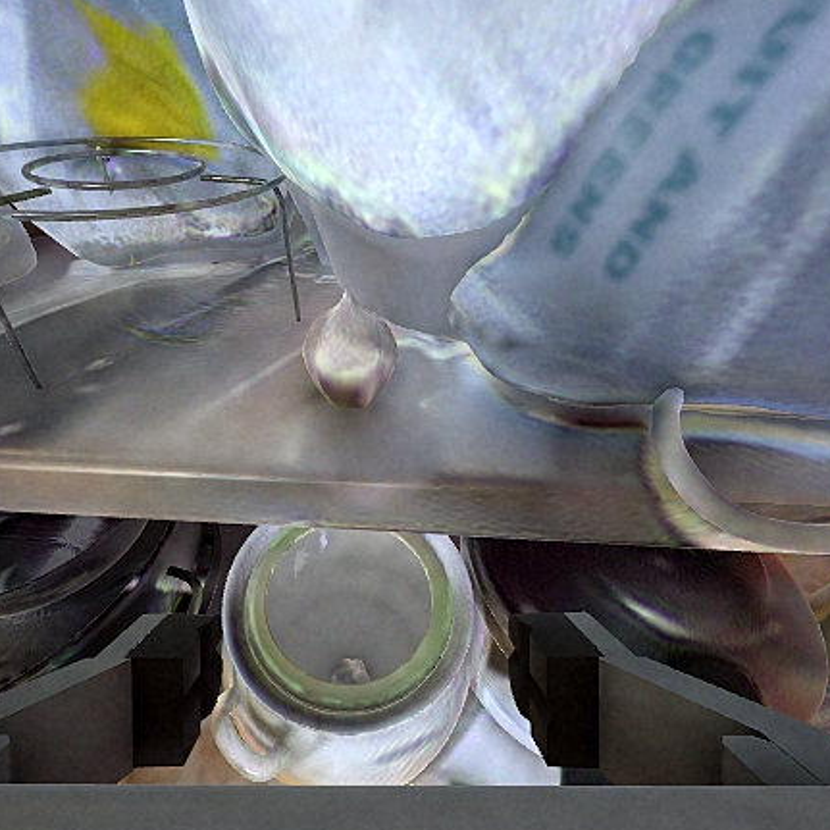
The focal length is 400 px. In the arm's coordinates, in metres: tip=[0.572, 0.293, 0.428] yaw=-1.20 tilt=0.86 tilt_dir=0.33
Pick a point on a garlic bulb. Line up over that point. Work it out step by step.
Garlic bulb: at (343, 370)
Spot straight below the gripper: (352, 821)
Offset right in the picture ≈ -0.007 m
Offset up in the picture ≈ 0.094 m
Picture right, in the arm's axes = (cos(yaw), sin(yaw)) = (cos(-1.20), sin(-1.20)) = (0.362, -0.932)
Picture up, in the arm's axes = (-sin(yaw), cos(yaw)) = (0.932, 0.362)
Move = offset right * picture right + offset up * picture up = -0.007 * (0.362, -0.932) + 0.094 * (0.932, 0.362) = (0.085, 0.041) m
New position = tip + move = (0.572, 0.293) + (0.085, 0.041) = (0.657, 0.334) m
Distance to move = sqrt(0.085^2 + 0.041^2) = 0.094 m
Lined up before the move (within 0.02 m)? 0.094 >= 0.02, so no
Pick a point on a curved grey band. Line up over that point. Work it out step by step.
Curved grey band: at (823, 540)
Spot straight below the gripper: (352, 821)
Offset right in the picture ≈ 0.120 m
Offset up in the picture ≈ 0.026 m
Picture right, in the arm's axes = (cos(yaw), sin(yaw)) = (cos(-1.20), sin(-1.20)) = (0.362, -0.932)
Picture up, in the arm's axes = (-sin(yaw), cos(yaw)) = (0.932, 0.362)
Move = offset right * picture right + offset up * picture up = 0.120 * (0.362, -0.932) + 0.026 * (0.932, 0.362) = (0.068, -0.102) m
New position = tip + move = (0.572, 0.293) + (0.068, -0.102) = (0.640, 0.191) m
Distance to move = sqrt(0.068^2 + (-0.102)^2) = 0.123 m
Lined up before the move (within 0.02 m)? 0.123 >= 0.02, so no
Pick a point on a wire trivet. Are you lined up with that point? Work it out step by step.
Wire trivet: at (112, 185)
Spot straight below the gripper: (352, 821)
Offset right in the picture ≈ -0.102 m
Offset up in the picture ≈ 0.150 m
Picture right, in the arm's axes = (cos(yaw), sin(yaw)) = (cos(-1.20), sin(-1.20)) = (0.362, -0.932)
Picture up, in the arm's axes = (-sin(yaw), cos(yaw)) = (0.932, 0.362)
Move = offset right * picture right + offset up * picture up = -0.102 * (0.362, -0.932) + 0.150 * (0.932, 0.362) = (0.103, 0.149) m
New position = tip + move = (0.572, 0.293) + (0.103, 0.149) = (0.675, 0.442) m
Distance to move = sqrt(0.103^2 + 0.149^2) = 0.181 m
Lined up (within 0.02 m)? 0.181 >= 0.02, so no
